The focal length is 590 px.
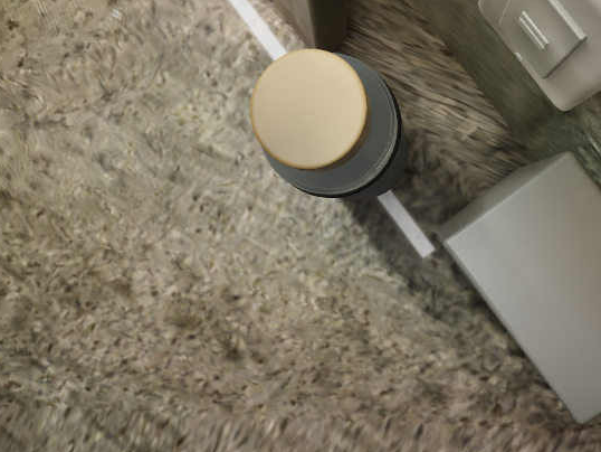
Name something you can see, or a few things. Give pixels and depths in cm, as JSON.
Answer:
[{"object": "grey box", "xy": [516, 239], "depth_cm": 29.3}]

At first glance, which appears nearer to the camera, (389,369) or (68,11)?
(389,369)

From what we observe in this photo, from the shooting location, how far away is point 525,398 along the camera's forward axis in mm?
439

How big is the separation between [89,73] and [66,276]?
17.4 cm

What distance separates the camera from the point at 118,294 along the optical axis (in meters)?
0.503

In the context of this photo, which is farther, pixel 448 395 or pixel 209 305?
pixel 209 305

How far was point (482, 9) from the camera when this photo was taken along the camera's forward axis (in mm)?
284

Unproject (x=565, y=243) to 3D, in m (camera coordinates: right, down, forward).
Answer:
(0.131, 0.009, 0.288)

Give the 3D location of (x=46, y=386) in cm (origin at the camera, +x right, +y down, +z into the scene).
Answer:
(-22.2, 14.0, 52.1)

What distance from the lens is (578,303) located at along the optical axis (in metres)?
0.288

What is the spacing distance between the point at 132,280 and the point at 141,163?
98mm

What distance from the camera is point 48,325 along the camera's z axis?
51.8 cm

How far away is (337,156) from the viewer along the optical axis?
0.767 feet

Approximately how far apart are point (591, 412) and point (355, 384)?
8.10 inches

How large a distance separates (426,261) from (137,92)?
0.891ft

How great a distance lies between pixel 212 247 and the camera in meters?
0.485

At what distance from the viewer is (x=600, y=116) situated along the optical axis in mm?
258
